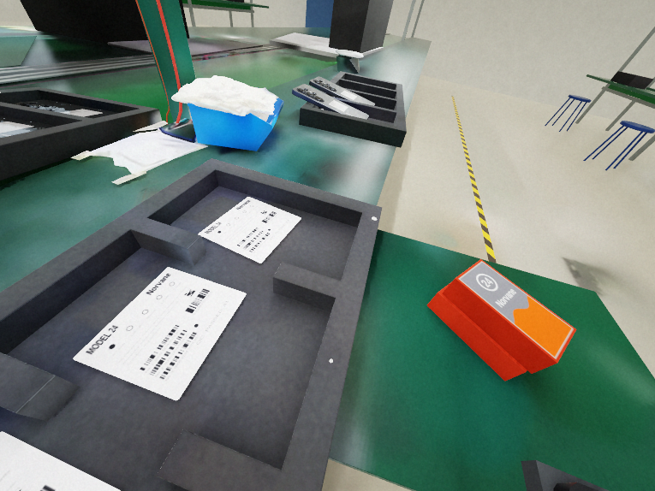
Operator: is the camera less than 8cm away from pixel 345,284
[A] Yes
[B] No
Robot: B
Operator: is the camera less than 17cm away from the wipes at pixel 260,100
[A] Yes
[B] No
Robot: B
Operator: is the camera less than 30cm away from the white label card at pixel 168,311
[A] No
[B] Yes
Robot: B
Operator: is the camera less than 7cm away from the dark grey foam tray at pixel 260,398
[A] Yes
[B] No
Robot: B
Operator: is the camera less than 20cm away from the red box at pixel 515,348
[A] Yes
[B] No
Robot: B
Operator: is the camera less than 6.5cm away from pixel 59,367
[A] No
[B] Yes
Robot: A
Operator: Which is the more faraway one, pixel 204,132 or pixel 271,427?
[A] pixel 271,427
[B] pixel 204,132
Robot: B
